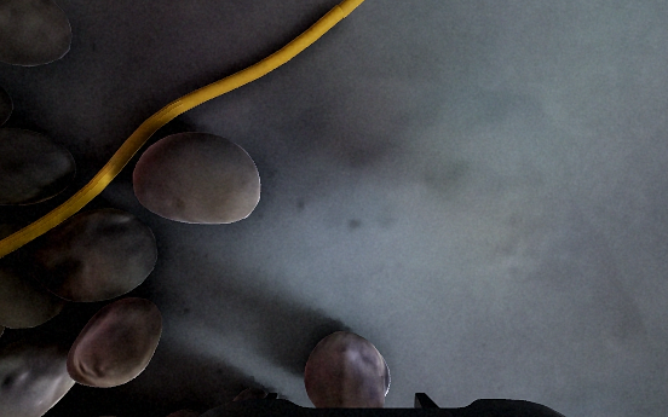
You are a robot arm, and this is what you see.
Operator: I'm wondering how far the yellow cord at (306, 40) is from the surface at (407, 139). Reply in plain English.
Robot: Estimated: 6.4 centimeters.
Operator: How long would a straight line from the surface at (145, 290) to the surface at (568, 44) be? Reply in plain English.
Robot: The distance is about 23.8 centimeters.
Operator: Tell me how far it is between the surface at (666, 349) and the surface at (349, 125). Reply in plain English.
Robot: That's roughly 20.8 centimeters.
Operator: How far into the scene is the yellow cord at (306, 40), counting from the camera? Reply in plain English.
Robot: Around 12.1 centimeters.
Operator: Is the camera closer to the surface at (145, 290) than to the surface at (116, 382)? Return a boolean.
Robot: False
